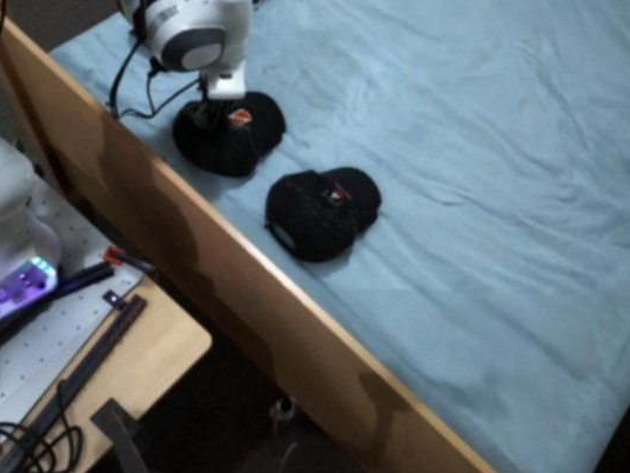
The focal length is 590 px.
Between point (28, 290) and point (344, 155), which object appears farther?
point (344, 155)

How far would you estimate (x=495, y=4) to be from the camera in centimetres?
163.2

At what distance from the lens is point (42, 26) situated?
2.356 m

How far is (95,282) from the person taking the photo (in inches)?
43.63

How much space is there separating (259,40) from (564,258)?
88.9cm

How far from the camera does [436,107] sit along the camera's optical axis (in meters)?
1.460

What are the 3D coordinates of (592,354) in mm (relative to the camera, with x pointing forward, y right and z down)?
(1224, 580, 246)

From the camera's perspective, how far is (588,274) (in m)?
1.312

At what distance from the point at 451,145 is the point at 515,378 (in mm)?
564

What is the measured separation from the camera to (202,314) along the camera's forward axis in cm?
196.5

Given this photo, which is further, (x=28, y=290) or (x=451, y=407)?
(x=451, y=407)

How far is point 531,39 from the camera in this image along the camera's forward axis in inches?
63.05

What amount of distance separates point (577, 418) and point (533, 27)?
1040 mm

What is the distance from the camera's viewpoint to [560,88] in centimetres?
154.1

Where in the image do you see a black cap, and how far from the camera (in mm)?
(303, 206), 1146 mm

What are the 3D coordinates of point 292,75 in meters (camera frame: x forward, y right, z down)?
(1.436, -0.055, -0.387)

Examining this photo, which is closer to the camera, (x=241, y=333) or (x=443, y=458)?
(x=443, y=458)

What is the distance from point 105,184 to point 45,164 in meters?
0.335
